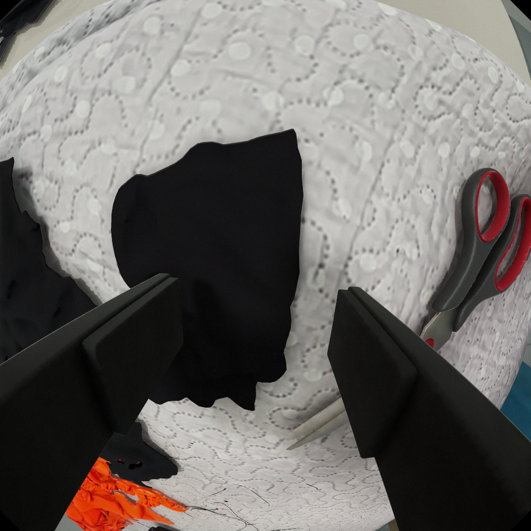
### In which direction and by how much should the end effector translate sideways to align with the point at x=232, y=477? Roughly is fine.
Left by 1 inch

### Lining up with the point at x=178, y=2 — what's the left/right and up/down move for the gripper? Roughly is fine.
Left by 1 inch, up by 5 inches

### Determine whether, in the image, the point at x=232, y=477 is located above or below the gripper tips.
Below

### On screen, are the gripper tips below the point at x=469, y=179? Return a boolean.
True

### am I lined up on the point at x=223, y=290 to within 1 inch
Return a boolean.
True

